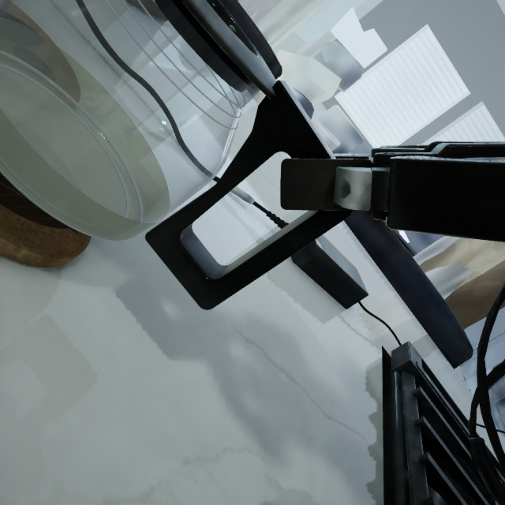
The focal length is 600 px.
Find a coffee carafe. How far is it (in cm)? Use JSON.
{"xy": [123, 80], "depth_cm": 22.0}
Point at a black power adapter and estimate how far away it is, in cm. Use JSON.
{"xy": [340, 286], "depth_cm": 65.9}
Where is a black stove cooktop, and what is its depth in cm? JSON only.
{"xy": [419, 495], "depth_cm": 45.5}
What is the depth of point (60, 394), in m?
0.239
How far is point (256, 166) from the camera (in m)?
0.263
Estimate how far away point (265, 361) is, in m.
0.420
